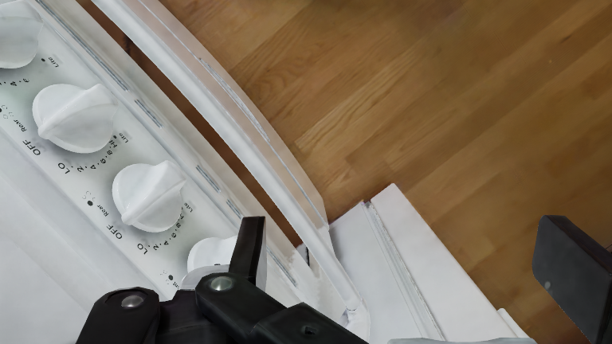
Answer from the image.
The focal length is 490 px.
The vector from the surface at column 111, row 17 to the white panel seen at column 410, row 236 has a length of 25.6 inches.
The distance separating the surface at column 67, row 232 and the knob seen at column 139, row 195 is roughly 1.9 inches.
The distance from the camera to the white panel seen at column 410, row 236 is 34.9 inches.
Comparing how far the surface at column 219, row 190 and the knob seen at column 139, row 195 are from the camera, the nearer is the knob seen at column 139, row 195.
